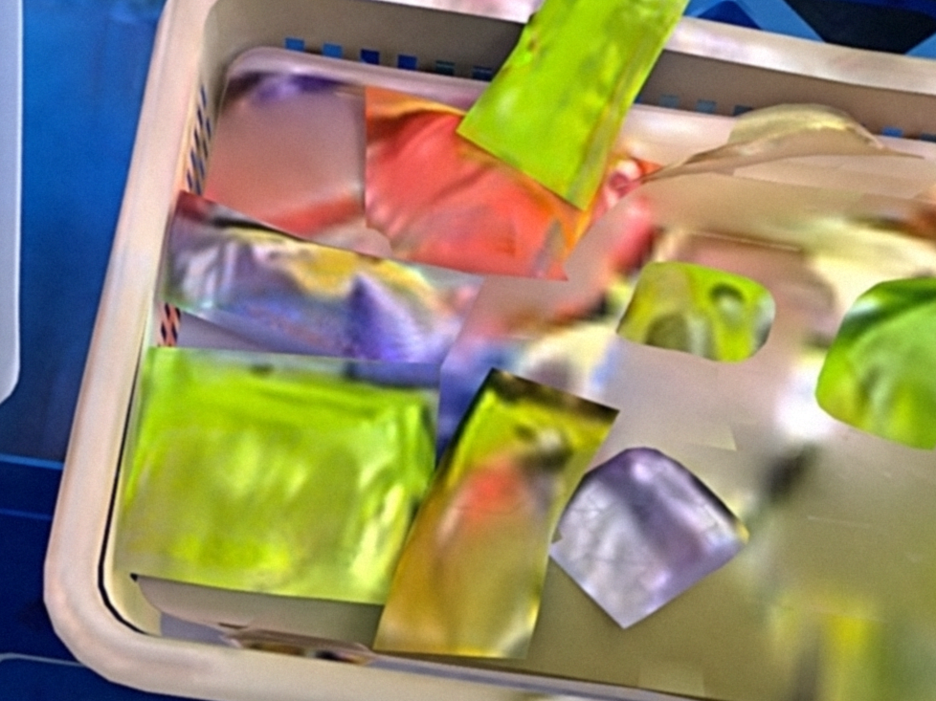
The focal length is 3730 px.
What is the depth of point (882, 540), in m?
1.11
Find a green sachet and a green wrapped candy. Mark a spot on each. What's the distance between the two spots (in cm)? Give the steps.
Green sachet: at (600, 57), depth ~ 118.0 cm
Green wrapped candy: at (719, 309), depth ~ 114.0 cm
Difference across the image ~ 8.5 cm
Depth difference = 118.0 - 114.0 = 4.0 cm
Total distance = sqrt(difference across the image**2 + depth difference**2) = sqrt(8.5**2 + 4.0**2) = 9.4 cm
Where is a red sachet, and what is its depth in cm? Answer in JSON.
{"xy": [487, 203], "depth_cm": 114.8}
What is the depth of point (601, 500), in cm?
110.3
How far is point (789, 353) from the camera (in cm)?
113.8
